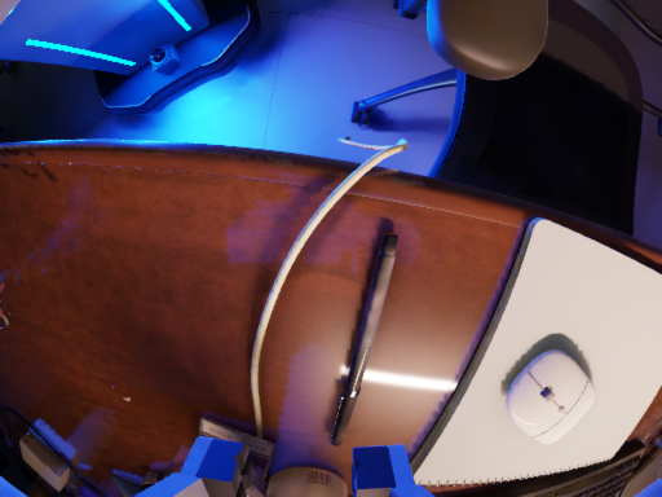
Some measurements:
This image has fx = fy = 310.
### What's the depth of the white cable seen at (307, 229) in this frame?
The white cable seen at (307, 229) sits about 0.140 metres away.

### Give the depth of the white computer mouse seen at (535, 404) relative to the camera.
Close to 0.152 metres.

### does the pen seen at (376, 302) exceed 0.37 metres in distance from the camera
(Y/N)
N.

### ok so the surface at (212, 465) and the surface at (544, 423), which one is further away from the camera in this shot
The surface at (544, 423) is the more distant one.

